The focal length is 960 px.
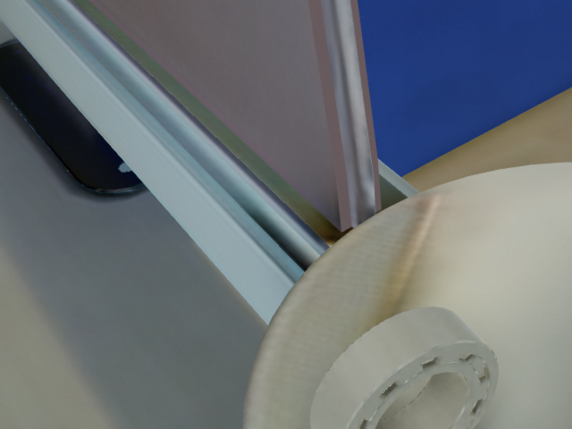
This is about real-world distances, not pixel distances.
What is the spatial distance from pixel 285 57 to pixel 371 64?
19.6 cm

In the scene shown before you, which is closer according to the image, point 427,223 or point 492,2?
point 427,223

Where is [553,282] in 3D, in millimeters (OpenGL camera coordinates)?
(72, -18, -258)

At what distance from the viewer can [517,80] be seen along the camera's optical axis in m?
0.552

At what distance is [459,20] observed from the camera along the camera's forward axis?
0.497 metres

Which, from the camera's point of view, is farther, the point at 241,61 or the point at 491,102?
the point at 491,102

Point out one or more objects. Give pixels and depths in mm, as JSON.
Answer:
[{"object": "white tape core ring", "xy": [407, 362], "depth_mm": 190}]

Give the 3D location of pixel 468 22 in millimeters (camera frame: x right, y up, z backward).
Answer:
(96, 100, -502)

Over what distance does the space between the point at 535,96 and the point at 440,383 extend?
0.387 m

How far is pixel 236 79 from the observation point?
326 millimetres

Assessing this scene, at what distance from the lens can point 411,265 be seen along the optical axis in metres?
0.268

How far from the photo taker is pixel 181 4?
0.341 m

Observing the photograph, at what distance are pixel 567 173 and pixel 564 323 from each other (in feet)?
0.201

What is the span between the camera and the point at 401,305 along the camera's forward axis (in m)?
0.258

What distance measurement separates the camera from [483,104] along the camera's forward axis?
1.788ft

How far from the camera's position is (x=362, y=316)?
256 millimetres

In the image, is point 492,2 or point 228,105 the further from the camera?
point 492,2
